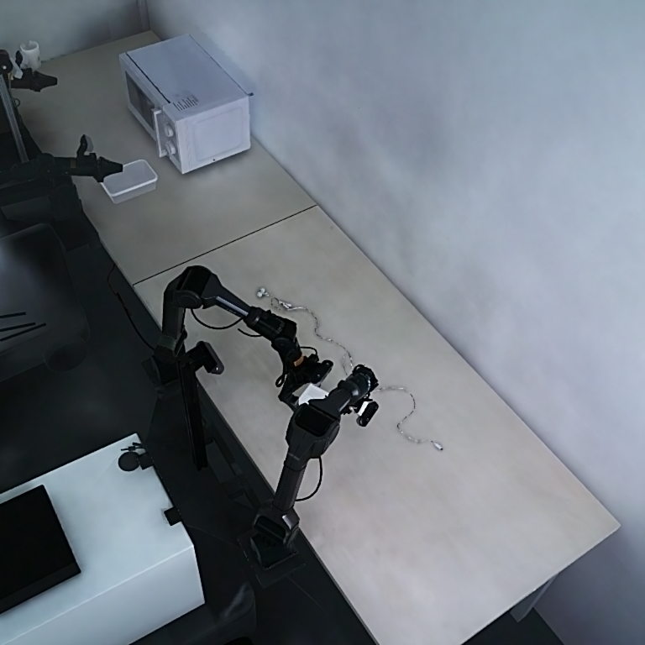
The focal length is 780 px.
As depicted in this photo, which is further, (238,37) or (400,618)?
(238,37)

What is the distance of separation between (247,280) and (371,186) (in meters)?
0.491

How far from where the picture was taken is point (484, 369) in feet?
7.413

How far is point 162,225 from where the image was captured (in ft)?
8.569

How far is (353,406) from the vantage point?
1.998 m

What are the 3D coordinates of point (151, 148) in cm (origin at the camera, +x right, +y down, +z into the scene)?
(-62.1, -63.3, 285.3)

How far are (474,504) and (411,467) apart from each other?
19.0cm

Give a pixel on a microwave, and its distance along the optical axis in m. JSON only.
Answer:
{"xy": [165, 98], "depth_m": 2.629}

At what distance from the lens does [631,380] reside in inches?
69.29

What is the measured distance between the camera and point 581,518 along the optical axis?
2029mm

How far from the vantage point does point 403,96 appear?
79.81 inches

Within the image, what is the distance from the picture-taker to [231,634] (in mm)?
2329

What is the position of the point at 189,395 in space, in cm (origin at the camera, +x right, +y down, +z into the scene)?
(-30.1, 16.4, 177.6)

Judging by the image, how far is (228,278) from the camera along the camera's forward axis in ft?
8.144

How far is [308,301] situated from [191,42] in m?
1.117

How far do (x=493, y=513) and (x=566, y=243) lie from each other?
2.402 ft

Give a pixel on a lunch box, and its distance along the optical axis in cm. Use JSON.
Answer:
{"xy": [137, 181], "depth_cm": 266.2}

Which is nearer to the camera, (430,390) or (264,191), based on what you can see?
(430,390)

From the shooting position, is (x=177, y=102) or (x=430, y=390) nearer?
(x=430, y=390)
